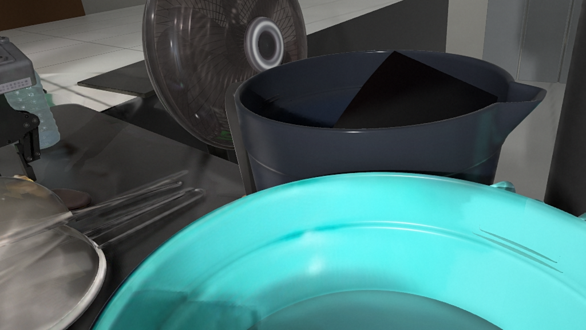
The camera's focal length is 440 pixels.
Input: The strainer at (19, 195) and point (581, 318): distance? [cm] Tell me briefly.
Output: Looks like 43.2 centimeters.
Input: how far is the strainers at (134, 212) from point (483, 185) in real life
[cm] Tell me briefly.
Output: About 41.3 centimeters apart.
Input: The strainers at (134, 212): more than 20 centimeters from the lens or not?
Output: Yes
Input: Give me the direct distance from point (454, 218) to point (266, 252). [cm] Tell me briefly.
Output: roughly 7.6 centimeters
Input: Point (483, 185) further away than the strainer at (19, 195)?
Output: No
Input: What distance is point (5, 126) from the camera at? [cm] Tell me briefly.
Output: Estimated at 48.2 centimeters.
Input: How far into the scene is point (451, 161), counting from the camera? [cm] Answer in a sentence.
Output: I'd say 19.5 centimeters.
